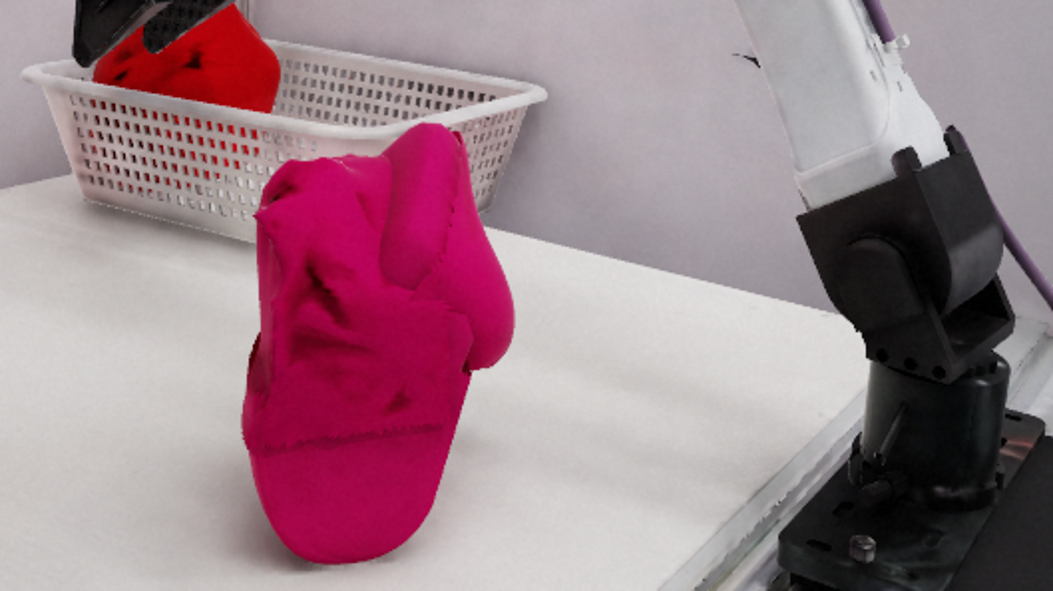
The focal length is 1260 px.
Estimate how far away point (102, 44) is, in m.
0.80
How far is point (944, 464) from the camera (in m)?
0.56
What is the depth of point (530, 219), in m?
1.09
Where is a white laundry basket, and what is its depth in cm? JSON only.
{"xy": [215, 196], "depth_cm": 92.4}
